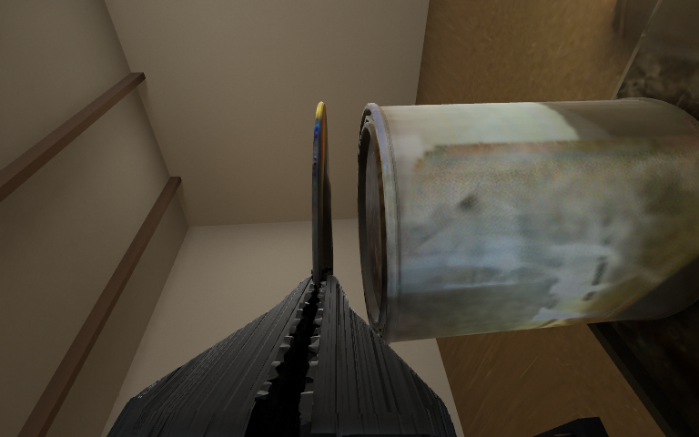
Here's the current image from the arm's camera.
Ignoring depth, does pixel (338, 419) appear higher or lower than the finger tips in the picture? lower
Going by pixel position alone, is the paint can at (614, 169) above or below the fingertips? above
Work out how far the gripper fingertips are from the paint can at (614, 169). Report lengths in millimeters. 111mm
